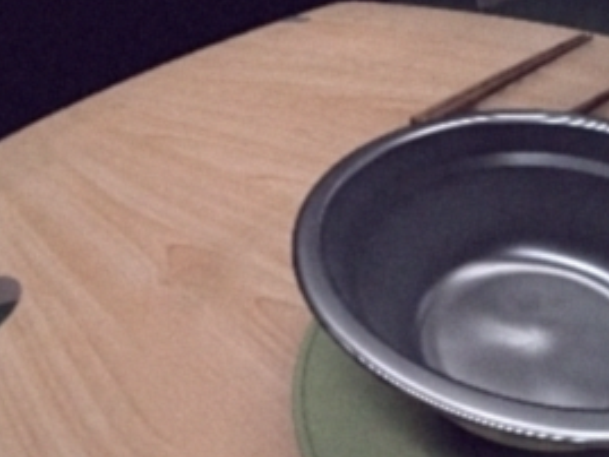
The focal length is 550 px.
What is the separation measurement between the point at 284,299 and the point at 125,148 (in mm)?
204

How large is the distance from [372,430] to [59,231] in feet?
0.668

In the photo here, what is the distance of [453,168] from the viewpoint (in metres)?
0.184

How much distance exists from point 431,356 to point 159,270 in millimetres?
124

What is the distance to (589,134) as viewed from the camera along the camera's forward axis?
0.565 feet

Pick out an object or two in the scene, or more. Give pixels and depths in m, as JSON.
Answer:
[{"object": "steel bowl", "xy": [519, 342], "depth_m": 0.158}]

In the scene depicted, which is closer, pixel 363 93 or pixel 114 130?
pixel 363 93

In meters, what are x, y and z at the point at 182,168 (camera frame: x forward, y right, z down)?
(0.310, -0.069, -0.035)

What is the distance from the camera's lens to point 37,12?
1.170m

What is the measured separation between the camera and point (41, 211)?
0.298 meters

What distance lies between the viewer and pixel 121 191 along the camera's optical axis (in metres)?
0.300

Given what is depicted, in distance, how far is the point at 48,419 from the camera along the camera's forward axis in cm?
16.6

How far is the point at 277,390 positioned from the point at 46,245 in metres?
0.164

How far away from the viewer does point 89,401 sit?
0.563ft

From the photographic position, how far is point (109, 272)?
0.234m

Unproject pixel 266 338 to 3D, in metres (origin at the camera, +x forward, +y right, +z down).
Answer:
(0.186, -0.013, 0.037)

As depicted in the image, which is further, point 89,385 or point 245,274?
point 245,274

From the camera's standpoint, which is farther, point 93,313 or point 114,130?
point 114,130
